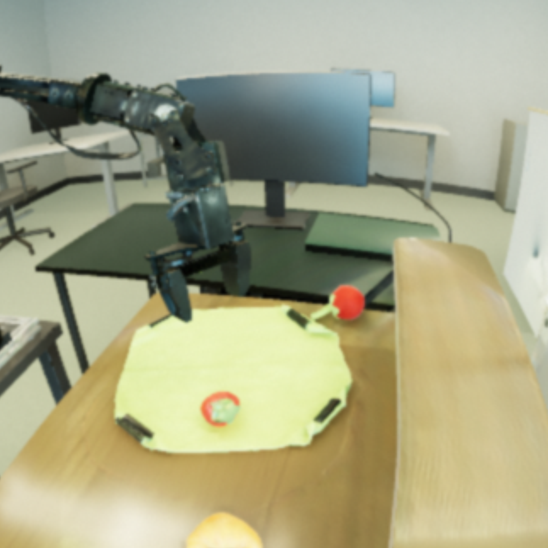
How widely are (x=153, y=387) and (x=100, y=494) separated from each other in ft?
0.548

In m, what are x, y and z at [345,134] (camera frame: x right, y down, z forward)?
(0.201, -0.396, 1.195)

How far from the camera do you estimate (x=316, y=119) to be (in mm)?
1194

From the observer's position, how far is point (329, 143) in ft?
3.985

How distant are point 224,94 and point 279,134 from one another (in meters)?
0.198

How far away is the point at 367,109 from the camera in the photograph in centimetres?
115.0

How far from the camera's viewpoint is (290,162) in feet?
4.142

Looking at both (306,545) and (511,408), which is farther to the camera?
(306,545)

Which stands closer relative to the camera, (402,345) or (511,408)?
(511,408)

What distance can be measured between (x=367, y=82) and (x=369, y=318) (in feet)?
2.483

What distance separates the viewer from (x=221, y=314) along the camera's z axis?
0.673 meters

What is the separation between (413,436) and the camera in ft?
0.896

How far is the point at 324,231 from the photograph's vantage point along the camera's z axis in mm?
1188

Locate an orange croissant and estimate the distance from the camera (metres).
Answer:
[206, 531], 0.310 metres

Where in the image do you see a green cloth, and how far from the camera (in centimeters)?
(279, 363), 55.5 centimeters

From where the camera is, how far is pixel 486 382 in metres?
0.325

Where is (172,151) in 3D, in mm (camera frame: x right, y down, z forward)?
(-77, -98, 332)

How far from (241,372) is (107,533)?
265mm

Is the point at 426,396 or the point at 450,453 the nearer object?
the point at 450,453
